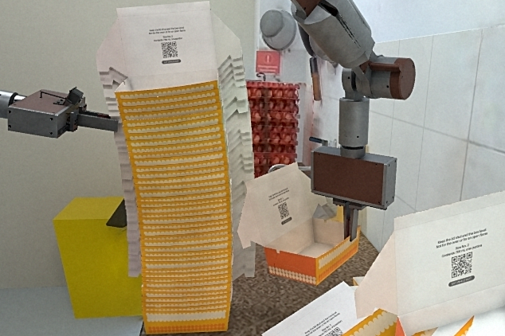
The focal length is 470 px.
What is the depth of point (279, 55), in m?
2.432
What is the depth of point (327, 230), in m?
0.969
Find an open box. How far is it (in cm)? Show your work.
Pixel: (278, 227)
Edge pixels: (246, 182), (335, 270)
Size in pixels = √((335 − 246)² + (270 − 182)²) = 125 px
Physical size ≈ 22.8 cm
Distance from the camera = focal length × physical size ÷ size in pixels = 470 × 22.8 ÷ 125 = 85.7 cm
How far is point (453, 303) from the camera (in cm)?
55.2
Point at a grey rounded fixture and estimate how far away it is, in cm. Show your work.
Pixel: (273, 21)
Edge pixels: (272, 9), (285, 48)
Size in pixels = √((285 − 272)² + (48 − 9)²) = 41 px
Physical size ≈ 19.9 cm
Distance from the camera = focal length × physical size ÷ size in pixels = 470 × 19.9 ÷ 41 = 228.1 cm
